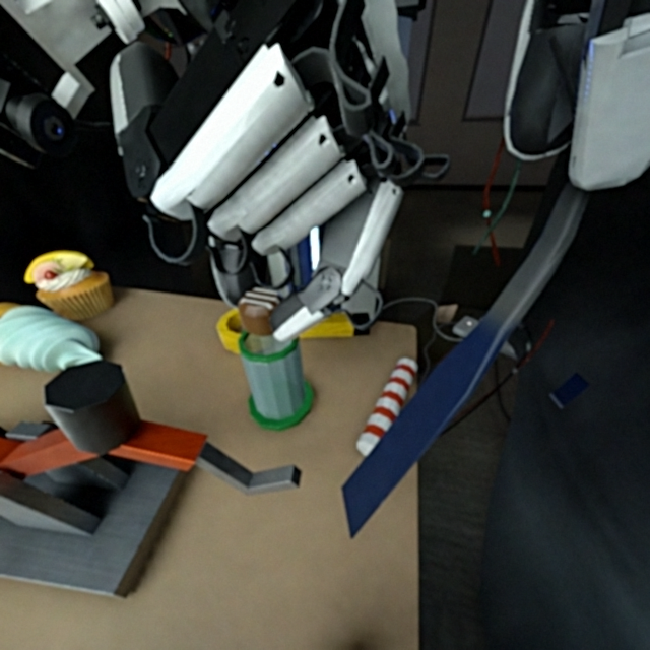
<question>When you look at this picture and think about how far things are from the camera, which would you say is nearer, the cupcake at <69, 299> or the surface at <306, 171>?</question>
<answer>surface at <306, 171></answer>
<question>Does the red-armed lever apparatus at <94, 541> sit beyond the 30 centimeters mark from the camera?</question>
<answer>No.</answer>
<question>What's the range from the camera to the green-rimmed container at <281, 384>? Report lengths in centimetres. No need to be exact. Leave out the unit.</question>
<answer>17</answer>
<question>In this picture, how far from the camera is the surface at <516, 131>? Report lengths in centimetres. No need to be exact. Leave out the unit.</question>
<answer>10</answer>
<question>Which one is closer to the lens, the surface at <349, 429> or the surface at <349, 622>, in this image?</question>
<answer>surface at <349, 622></answer>
<question>Is the surface at <55, 590> more than 6 centimeters from where the picture was taken?</question>
<answer>Yes.</answer>
<question>How far back from the lens is the surface at <154, 169>? Report lengths in centimetres. No need to be exact. Leave out the unit.</question>
<answer>7</answer>
<question>Check whether the distance from the camera to the surface at <57, 633> is below 7.3 centimeters.</question>
<answer>No.</answer>
